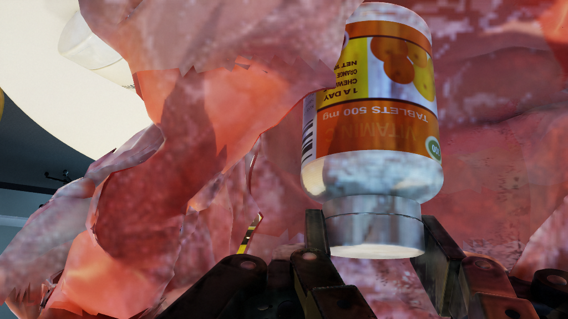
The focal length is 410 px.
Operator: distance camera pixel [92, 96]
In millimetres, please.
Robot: ~330mm
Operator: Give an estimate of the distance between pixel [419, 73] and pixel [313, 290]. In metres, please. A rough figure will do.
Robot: ~0.10m
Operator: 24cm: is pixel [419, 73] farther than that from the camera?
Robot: No
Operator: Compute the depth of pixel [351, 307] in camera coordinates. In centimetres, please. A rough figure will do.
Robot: ~9cm
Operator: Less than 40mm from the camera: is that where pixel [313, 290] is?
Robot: No
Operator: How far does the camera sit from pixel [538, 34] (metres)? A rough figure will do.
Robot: ~0.22m
